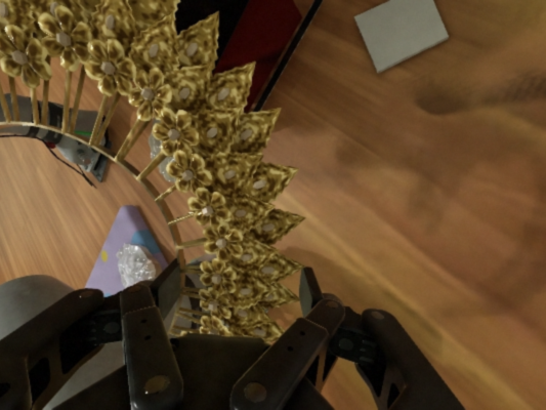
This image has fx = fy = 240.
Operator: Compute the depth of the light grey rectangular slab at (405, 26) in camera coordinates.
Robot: 15.5 in
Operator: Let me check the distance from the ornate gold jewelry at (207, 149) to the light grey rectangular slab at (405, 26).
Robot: 17.8 in
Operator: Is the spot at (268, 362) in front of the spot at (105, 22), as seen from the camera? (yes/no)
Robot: yes
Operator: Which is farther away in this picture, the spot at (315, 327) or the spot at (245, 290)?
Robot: the spot at (245, 290)
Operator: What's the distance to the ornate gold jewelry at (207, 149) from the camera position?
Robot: 5.0 in
